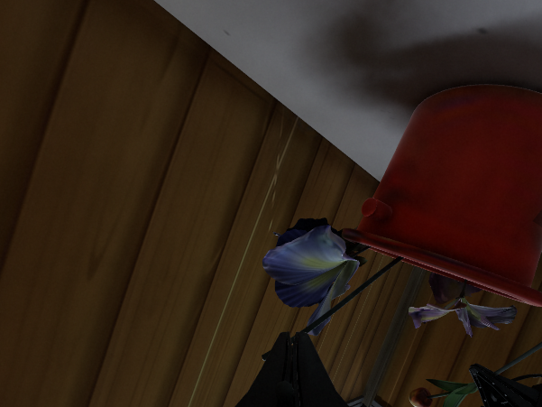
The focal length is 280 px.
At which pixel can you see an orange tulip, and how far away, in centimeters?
[458,393], 37.3 centimeters

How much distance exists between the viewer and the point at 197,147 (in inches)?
16.06

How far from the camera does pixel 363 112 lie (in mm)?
362

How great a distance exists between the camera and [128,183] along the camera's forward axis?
368 mm

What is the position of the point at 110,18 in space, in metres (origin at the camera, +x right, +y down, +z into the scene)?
(-0.155, -0.178, 0.342)

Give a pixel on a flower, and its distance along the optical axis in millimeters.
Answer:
(339, 307), 187 millimeters

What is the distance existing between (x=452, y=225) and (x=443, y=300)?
21.2cm

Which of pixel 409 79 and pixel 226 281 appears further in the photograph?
pixel 226 281

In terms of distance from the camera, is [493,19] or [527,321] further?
[527,321]

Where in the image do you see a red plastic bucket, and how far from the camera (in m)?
(493,230), 0.188 m

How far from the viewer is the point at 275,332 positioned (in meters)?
0.551

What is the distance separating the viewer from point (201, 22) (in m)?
0.338

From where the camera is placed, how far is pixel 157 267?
1.307 feet

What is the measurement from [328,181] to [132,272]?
0.379 meters

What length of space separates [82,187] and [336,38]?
1.001 feet

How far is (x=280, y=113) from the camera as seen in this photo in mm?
474

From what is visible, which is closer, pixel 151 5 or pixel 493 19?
pixel 493 19

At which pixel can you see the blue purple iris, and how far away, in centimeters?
(311, 259), 22.4 centimeters

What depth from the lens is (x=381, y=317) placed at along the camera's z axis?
2.738 feet

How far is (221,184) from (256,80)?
0.149 m

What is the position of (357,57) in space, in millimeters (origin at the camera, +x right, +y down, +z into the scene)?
(86, -128, 272)
